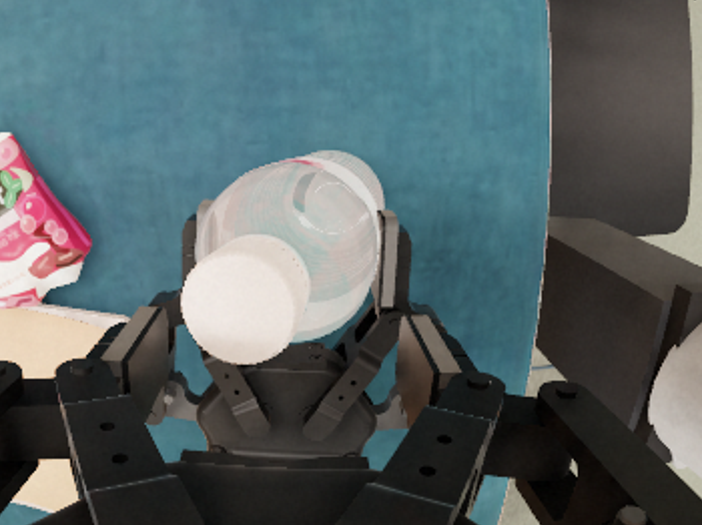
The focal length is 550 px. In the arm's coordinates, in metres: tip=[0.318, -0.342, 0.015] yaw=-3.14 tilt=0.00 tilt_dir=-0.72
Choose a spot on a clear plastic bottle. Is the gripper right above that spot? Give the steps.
Clear plastic bottle: pixel (323, 187)
Where the gripper would land: (282, 339)
Gap right in the picture ≈ 0.012 m
Gap up in the picture ≈ 0.038 m
Picture right, in the arm's axes = (cos(yaw), sin(yaw)) = (cos(-3.14), sin(-3.14)) = (-1.000, -0.002)
Picture up, in the arm's axes = (-sin(yaw), cos(yaw)) = (0.002, -1.000)
Move = gap right * picture right + gap up * picture up = 0.012 * (-1.000, -0.002) + 0.038 * (0.002, -1.000) = (-0.012, -0.038) m
Target = tip + move = (0.318, -0.342) + (-0.012, -0.038) = (0.306, -0.380) m
Length of the move = sqrt((-0.012)^2 + (-0.038)^2) = 0.040 m
Lined up (within 0.02 m)? 0.040 >= 0.02, so no
